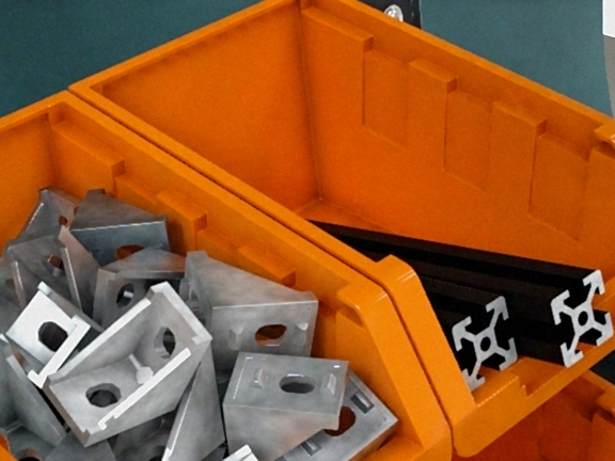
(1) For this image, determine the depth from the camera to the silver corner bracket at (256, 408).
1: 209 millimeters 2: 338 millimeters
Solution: 2
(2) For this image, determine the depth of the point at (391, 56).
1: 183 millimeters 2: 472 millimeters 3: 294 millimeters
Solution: 2
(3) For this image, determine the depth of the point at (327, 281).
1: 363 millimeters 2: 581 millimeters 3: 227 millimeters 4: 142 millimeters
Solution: 1
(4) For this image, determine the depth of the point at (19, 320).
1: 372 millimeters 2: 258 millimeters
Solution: 1
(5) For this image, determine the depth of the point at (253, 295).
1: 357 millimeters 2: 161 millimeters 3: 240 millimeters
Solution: 1
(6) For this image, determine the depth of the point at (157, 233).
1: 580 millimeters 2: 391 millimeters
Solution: 2
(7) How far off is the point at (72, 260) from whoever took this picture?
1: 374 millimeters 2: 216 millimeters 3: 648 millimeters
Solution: 1
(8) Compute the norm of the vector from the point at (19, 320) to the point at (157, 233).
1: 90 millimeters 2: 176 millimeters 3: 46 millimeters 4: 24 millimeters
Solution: 3
